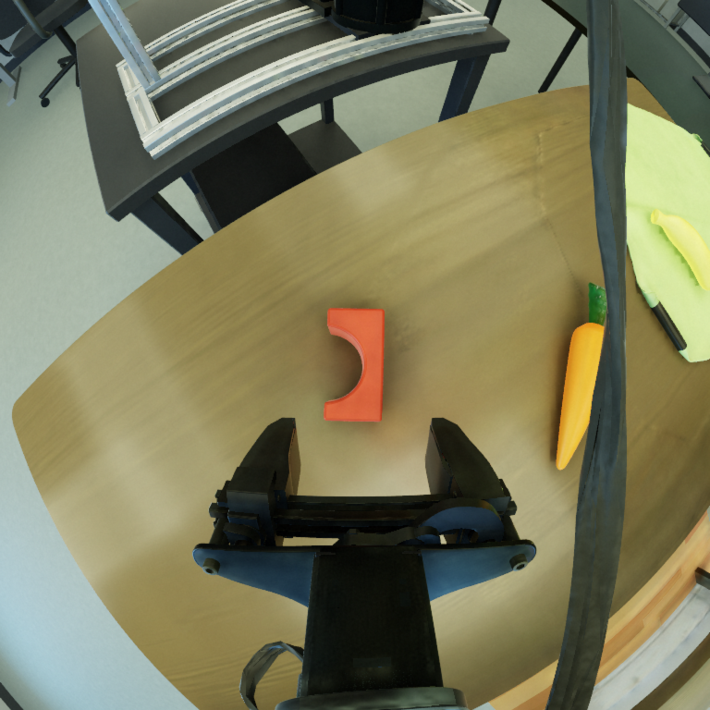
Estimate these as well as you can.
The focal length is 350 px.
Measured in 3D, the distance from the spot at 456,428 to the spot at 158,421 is 18.5 centimeters.
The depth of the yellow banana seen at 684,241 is 19.9 centimeters.
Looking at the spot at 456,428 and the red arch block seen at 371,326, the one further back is the red arch block seen at 371,326.
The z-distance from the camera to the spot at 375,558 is 7.7 centimeters.
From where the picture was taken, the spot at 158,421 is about 20.3 centimeters away.
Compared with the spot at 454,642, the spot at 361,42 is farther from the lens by 4.0 centimeters.
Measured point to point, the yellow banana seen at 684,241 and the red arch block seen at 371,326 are 29.5 centimeters apart.
